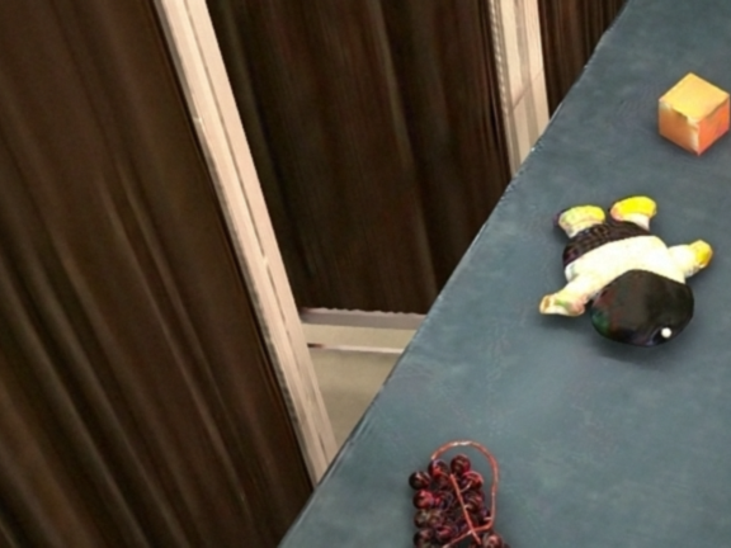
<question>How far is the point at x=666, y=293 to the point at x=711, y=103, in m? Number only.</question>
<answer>0.25</answer>
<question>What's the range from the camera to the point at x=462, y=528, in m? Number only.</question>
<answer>1.41</answer>
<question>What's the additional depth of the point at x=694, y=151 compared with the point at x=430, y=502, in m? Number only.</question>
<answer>0.23</answer>
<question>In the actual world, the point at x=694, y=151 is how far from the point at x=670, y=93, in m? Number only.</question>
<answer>0.06</answer>
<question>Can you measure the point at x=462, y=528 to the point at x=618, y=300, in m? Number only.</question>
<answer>0.26</answer>
